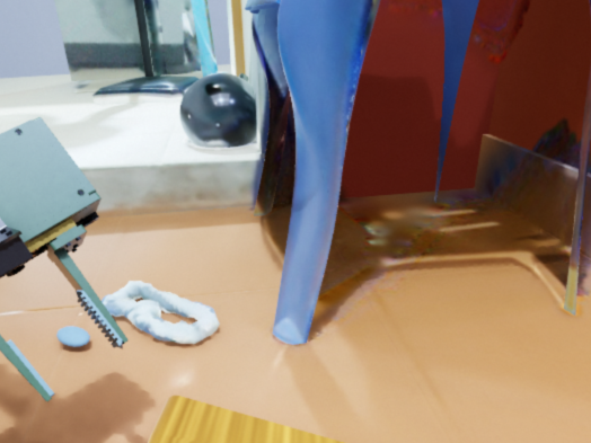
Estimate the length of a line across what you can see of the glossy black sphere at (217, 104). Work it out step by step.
Physical span ≈ 16.1 cm
Opposite edges: (215, 73), (220, 148)
Span in the image = √((220 - 215)² + (148 - 73)²) = 75 px
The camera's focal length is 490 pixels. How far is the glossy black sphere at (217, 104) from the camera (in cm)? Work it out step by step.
Depth = focal length × physical span / span in the image = 490 × 16.1 / 75 = 105.2 cm
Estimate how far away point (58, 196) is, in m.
0.337
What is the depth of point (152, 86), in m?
1.783
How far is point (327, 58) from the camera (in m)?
0.453
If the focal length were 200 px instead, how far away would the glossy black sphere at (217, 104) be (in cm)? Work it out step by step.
Depth = focal length × physical span / span in the image = 200 × 16.1 / 75 = 42.9 cm
